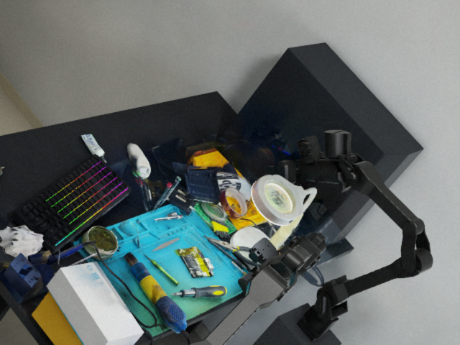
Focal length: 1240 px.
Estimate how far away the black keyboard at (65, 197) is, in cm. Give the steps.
True span ≈ 13.5 cm
Opposite edges: (53, 182), (88, 225)
Span in the image = sqrt((88 - 53)^2 + (225 - 182)^2) = 55 px
Distance = focal length * true span / span in the image = 1240 * 13.5 / 55 = 304.4 cm
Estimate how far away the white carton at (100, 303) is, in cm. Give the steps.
True span ≈ 11.8 cm
Opposite edges: (70, 324), (117, 292)
Span in the image = sqrt((117 - 70)^2 + (324 - 292)^2) = 57 px
Distance = focal length * true span / span in the image = 1240 * 11.8 / 57 = 256.7 cm
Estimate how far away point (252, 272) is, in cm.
307.0
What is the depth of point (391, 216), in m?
2.975
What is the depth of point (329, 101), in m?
3.308
